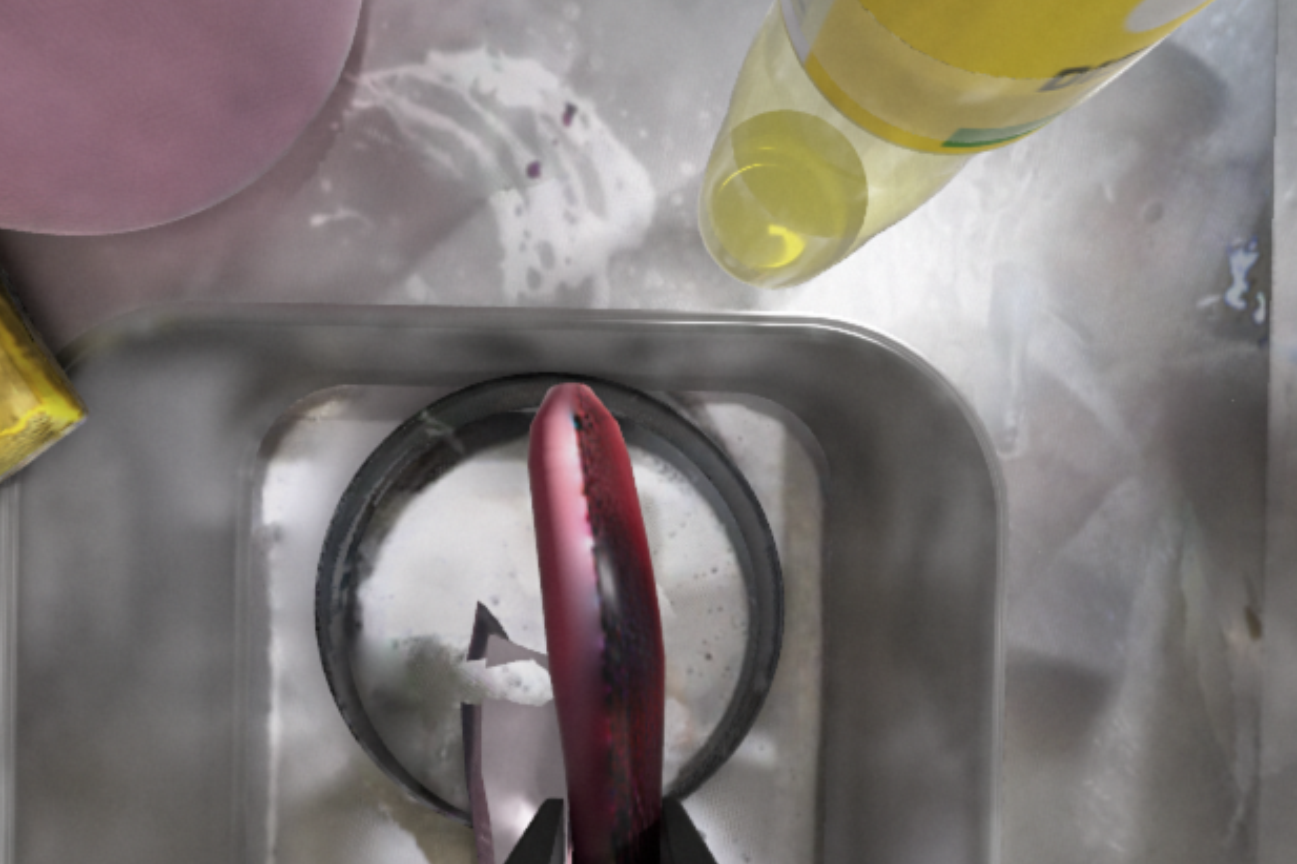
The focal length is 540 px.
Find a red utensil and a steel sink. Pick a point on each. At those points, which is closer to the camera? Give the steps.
Red utensil: at (591, 600), depth ≈ 7.9 cm
Steel sink: at (913, 524), depth ≈ 28.0 cm
Depths: 7.9 < 28.0
Closer: red utensil
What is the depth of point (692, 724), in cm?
34.2
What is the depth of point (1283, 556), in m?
0.223
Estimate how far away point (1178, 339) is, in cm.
22.5
